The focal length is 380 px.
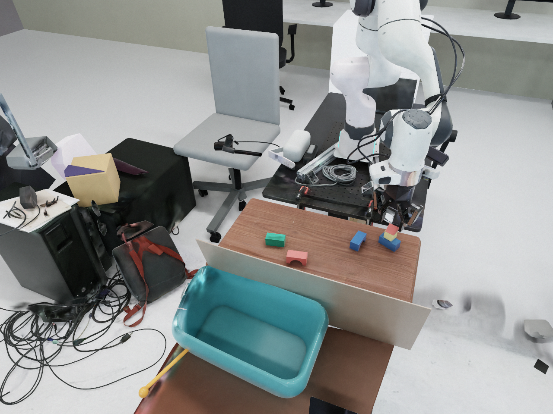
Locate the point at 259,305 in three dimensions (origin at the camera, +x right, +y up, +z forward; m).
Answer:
(-0.050, -0.289, 1.129)

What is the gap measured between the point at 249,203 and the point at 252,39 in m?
1.185

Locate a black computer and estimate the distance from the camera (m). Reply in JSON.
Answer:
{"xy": [49, 270], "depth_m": 1.785}

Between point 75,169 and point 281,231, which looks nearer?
point 281,231

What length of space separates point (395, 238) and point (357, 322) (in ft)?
0.972

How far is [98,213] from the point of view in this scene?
185.7 centimetres

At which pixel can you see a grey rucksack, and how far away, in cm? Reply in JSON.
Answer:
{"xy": [157, 263], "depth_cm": 195.2}

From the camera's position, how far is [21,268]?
6.257ft

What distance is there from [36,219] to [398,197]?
1513 mm

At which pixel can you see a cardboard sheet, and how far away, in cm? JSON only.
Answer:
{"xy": [342, 301], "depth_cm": 97.3}

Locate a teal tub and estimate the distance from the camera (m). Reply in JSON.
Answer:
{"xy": [245, 345], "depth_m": 1.101}

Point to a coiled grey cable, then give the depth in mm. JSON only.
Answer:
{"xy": [352, 172], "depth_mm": 1513}

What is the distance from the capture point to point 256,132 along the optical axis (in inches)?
91.61

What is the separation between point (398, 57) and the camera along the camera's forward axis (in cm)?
99.3

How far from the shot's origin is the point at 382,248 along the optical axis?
1.197m

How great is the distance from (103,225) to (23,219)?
13.43 inches

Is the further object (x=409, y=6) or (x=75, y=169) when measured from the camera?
(x=75, y=169)

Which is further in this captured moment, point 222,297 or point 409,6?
point 222,297

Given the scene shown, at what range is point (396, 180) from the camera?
38.64 inches

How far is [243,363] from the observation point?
895 mm

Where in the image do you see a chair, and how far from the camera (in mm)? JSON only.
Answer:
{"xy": [239, 89], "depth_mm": 2359}

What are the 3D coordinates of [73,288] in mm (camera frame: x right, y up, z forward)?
(-970, -389, 1834)

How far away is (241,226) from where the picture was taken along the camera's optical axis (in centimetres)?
128.9
